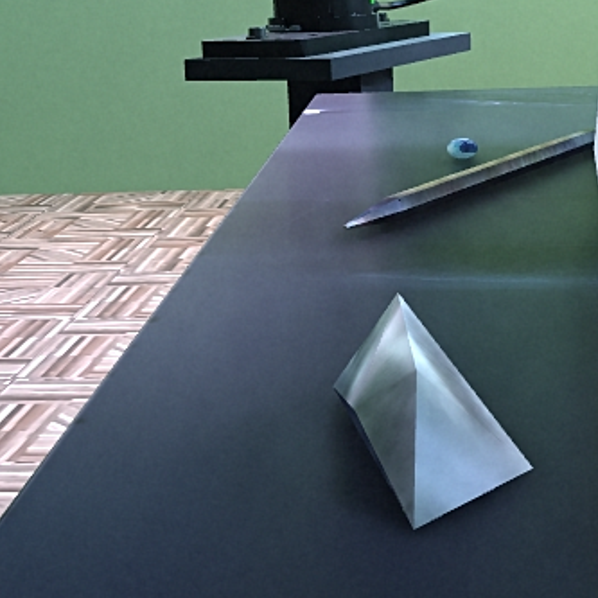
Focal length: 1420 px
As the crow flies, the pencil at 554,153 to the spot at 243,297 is 19.9 centimeters.
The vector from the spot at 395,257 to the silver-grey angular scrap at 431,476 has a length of 16.4 centimeters.
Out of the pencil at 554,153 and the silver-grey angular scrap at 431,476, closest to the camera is the silver-grey angular scrap.
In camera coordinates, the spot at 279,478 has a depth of 20.3 centimeters.
